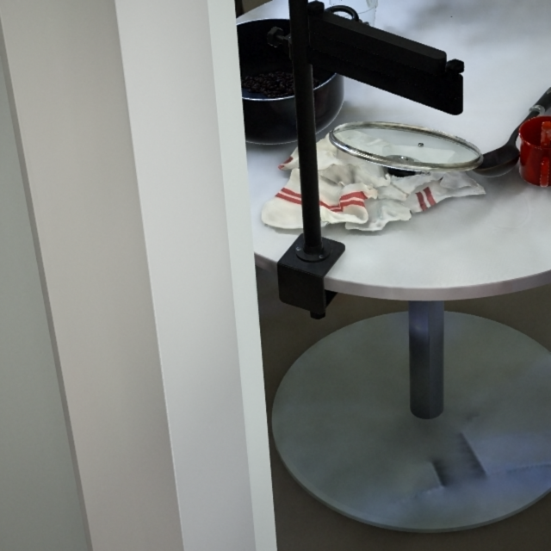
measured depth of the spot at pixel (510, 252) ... 2.8m.
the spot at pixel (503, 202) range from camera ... 2.9m.
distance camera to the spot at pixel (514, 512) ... 3.4m.
